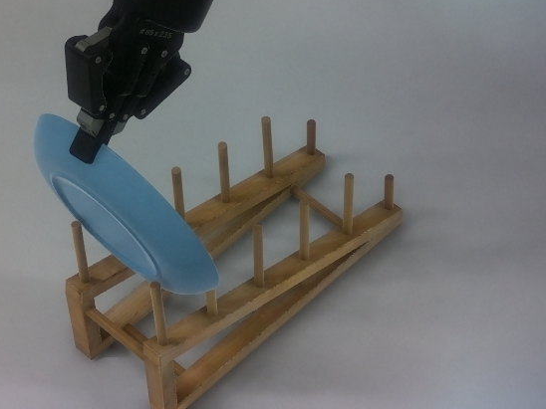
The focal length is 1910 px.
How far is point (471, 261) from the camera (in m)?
1.738
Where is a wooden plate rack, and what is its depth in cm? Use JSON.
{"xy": [320, 255], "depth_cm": 169.6}
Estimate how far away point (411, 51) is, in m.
1.914
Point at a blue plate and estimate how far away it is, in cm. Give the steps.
Position in the image: (112, 194)
Endpoints: (35, 124), (204, 292)
Apparent size = sqrt((204 - 35)**2 + (292 - 124)**2) = 238 px
Actual size ~ 18.8 cm
Distance = focal length * actual size / apparent size = 1910 * 18.8 / 238 = 150.9 cm
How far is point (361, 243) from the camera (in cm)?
173.4
